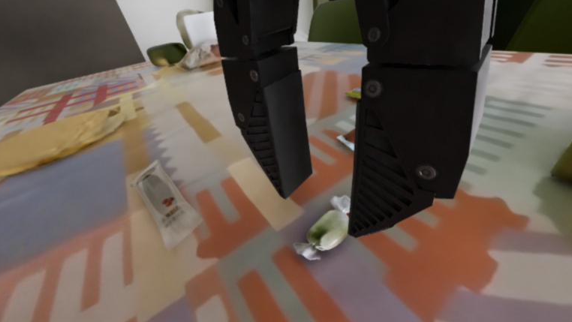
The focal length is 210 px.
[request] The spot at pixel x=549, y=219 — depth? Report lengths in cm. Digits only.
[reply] 12.7
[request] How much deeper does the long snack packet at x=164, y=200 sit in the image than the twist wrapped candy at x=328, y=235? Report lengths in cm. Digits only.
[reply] 3.7
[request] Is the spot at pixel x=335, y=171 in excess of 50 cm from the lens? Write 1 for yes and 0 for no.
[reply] 0
